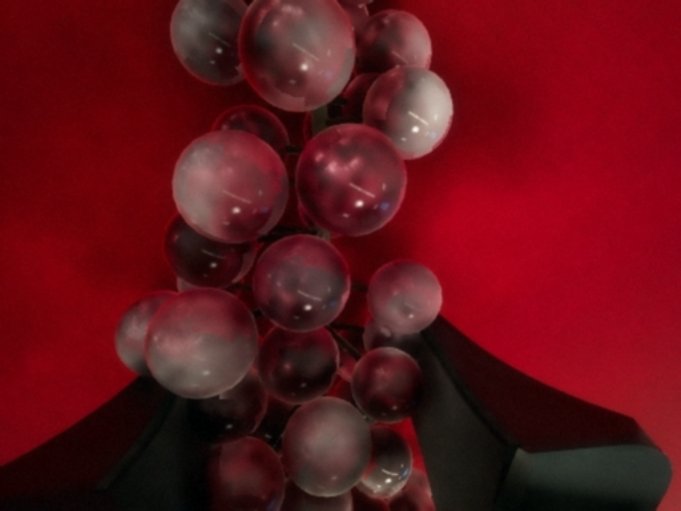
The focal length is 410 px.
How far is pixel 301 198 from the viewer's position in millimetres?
65

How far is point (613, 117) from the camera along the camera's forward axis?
117 mm

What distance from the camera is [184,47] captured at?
73 millimetres

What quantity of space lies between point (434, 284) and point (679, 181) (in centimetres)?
9.7

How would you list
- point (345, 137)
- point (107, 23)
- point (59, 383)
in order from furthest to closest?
point (59, 383) → point (107, 23) → point (345, 137)

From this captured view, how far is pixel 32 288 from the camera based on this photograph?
122mm

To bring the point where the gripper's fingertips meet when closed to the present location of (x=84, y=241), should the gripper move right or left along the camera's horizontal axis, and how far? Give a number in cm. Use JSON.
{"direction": "left", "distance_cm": 6.5}

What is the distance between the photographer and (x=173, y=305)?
0.213 ft

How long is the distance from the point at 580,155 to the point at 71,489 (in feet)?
0.455

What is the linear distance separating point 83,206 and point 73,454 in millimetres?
75

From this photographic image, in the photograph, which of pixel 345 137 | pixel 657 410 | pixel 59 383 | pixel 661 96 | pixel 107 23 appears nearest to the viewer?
pixel 345 137

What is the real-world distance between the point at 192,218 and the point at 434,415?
0.065 meters

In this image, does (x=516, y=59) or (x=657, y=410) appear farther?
(x=657, y=410)

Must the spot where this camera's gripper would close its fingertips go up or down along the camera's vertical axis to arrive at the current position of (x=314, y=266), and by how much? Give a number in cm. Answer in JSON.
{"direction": "up", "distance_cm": 1.8}

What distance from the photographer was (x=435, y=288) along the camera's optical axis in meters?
0.090

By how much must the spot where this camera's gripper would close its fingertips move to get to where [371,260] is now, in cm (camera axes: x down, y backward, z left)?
(-1.8, -0.6, -1.8)

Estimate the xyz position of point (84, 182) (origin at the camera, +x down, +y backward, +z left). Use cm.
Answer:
(-1.9, -11.0, 6.9)

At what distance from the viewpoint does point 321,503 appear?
0.282ft

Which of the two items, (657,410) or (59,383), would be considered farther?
(657,410)

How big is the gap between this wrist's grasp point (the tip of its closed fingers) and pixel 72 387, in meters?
0.087

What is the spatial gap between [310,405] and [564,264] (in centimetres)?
10.1

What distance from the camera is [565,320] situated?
5.81 inches

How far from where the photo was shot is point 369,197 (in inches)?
2.38

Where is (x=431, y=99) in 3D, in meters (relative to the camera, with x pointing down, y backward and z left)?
(-0.027, -0.071, -0.016)

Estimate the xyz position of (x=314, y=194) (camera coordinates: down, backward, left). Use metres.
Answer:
(-0.009, -0.062, 0.004)

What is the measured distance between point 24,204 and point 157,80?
51 mm
